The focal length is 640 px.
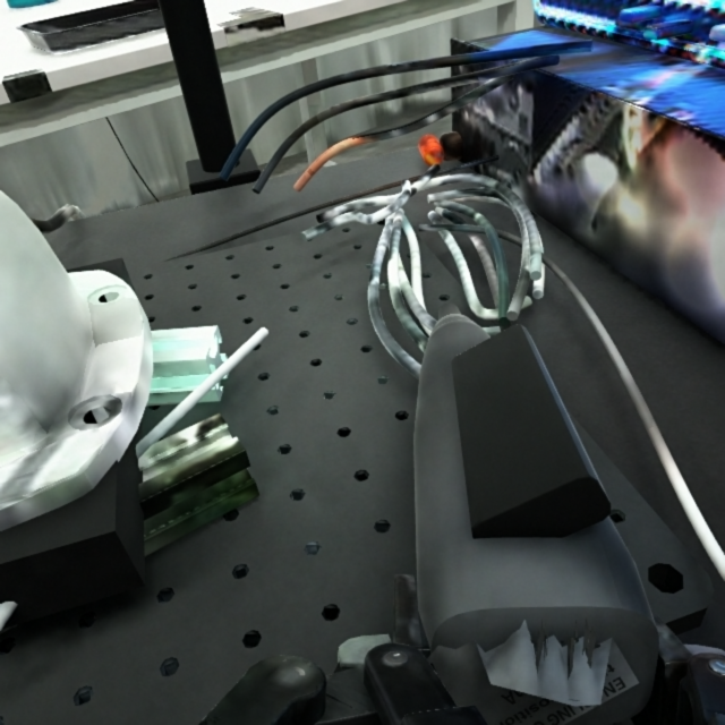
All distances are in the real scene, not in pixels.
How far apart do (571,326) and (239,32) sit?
0.76 metres

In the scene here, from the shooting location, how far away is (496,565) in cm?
12.5

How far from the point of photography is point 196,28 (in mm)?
469

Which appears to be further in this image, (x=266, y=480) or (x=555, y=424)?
(x=266, y=480)

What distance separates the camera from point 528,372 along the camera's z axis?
17.5 cm

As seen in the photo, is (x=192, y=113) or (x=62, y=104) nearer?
(x=192, y=113)

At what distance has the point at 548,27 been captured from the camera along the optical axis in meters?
0.45

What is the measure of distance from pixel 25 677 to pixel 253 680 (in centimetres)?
12.7

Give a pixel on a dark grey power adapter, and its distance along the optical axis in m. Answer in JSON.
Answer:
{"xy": [487, 537], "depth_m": 0.132}

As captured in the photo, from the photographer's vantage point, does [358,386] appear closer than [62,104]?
Yes

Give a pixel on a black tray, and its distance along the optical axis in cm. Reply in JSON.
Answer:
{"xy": [137, 23], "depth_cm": 87.2}

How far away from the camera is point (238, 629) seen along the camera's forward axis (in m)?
0.20

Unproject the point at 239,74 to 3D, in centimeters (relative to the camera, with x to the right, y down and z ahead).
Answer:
(-18.0, -42.2, 93.0)

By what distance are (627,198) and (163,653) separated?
0.29m

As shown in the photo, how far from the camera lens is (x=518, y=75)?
0.39 m

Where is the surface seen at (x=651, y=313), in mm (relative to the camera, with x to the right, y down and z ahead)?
(147, -25, 323)

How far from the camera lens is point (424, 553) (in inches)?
5.41

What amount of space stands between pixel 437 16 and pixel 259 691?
1190mm

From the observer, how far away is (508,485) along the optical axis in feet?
0.45
